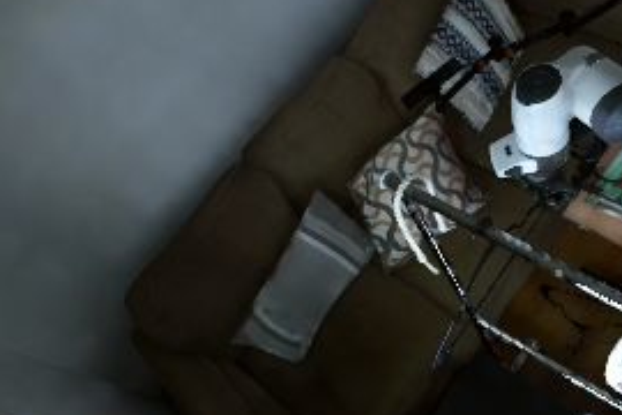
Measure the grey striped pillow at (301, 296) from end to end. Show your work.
Actual span ≈ 58.0 cm
Endpoints: (270, 352), (347, 217)
Apparent span = √((347 − 270)² + (352 − 217)²) = 155 px
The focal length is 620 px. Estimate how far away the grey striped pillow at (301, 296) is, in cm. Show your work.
Distance from the camera = focal length × actual span ÷ apparent span = 620 × 58.0 ÷ 155 = 232.0 cm
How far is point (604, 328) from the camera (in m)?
2.490
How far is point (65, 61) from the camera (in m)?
1.846
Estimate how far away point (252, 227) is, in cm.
227.2
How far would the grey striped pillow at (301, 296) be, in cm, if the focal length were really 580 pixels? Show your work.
Distance from the camera = focal length × actual span ÷ apparent span = 580 × 58.0 ÷ 155 = 217.0 cm
